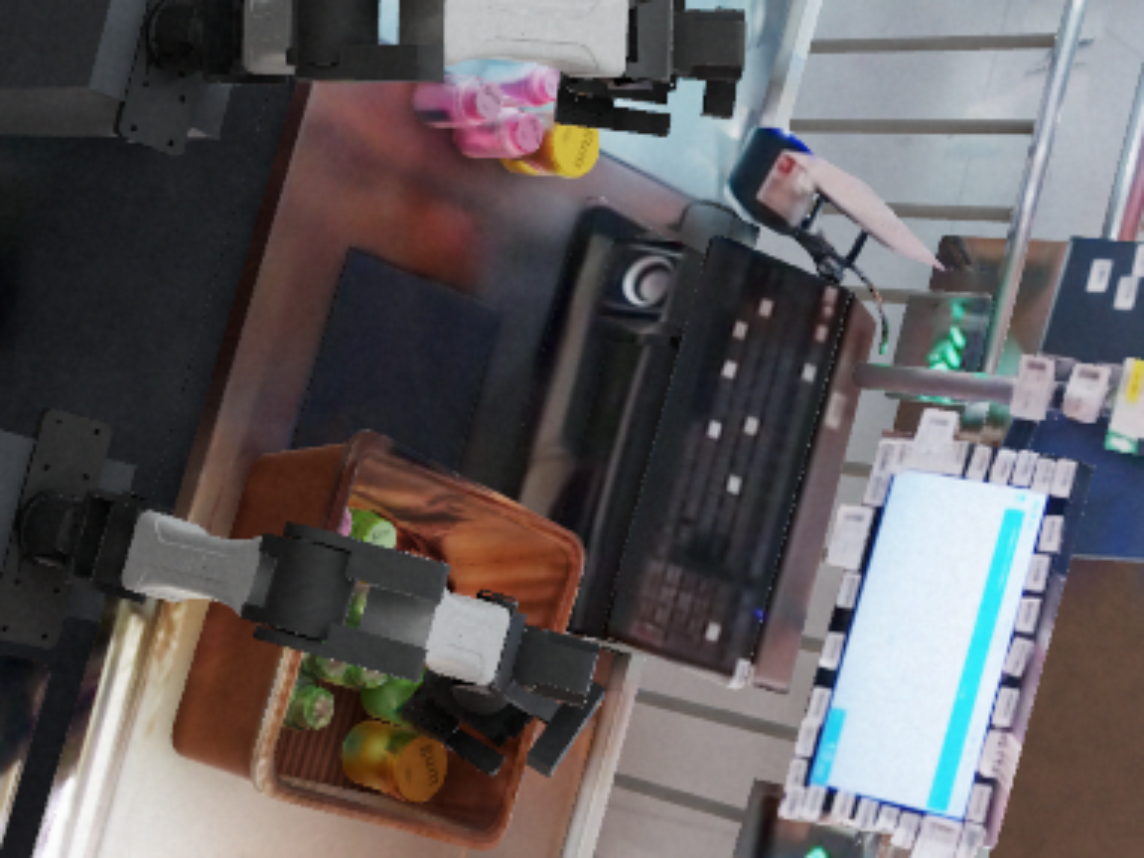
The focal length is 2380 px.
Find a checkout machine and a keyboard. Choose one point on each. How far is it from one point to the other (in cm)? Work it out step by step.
Checkout machine: pixel (1026, 504), depth ≈ 208.1 cm
Keyboard: pixel (716, 430), depth ≈ 224.4 cm
Gap across the image ≈ 26.8 cm
Depth gap = 224.4 - 208.1 = 16.3 cm
Distance = √(gap across the image² + depth gap²) = √(26.8² + 16.3²) = 31.4 cm
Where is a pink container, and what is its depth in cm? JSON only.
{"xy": [439, 102], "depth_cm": 222.6}
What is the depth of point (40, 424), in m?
2.014
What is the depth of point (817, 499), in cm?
231.5
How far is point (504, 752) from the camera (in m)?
2.205
